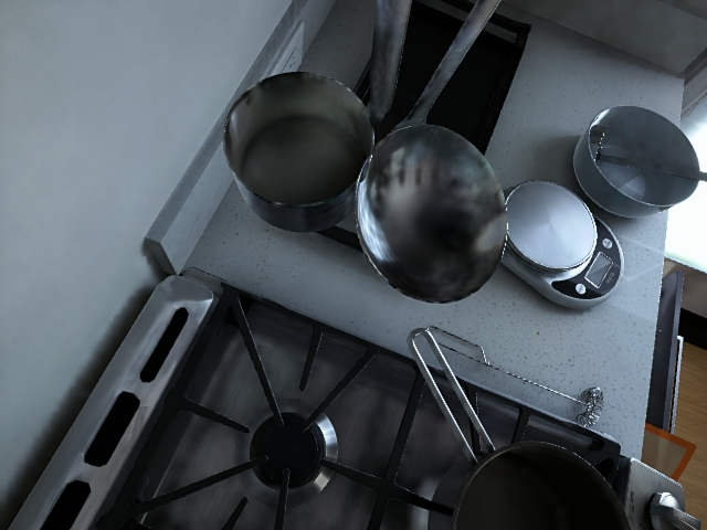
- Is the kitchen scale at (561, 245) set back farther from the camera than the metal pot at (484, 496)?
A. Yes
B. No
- A
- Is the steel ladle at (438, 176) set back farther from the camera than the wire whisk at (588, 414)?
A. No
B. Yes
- A
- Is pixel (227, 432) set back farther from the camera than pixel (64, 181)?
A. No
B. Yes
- B
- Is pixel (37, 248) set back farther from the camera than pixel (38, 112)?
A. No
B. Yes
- B
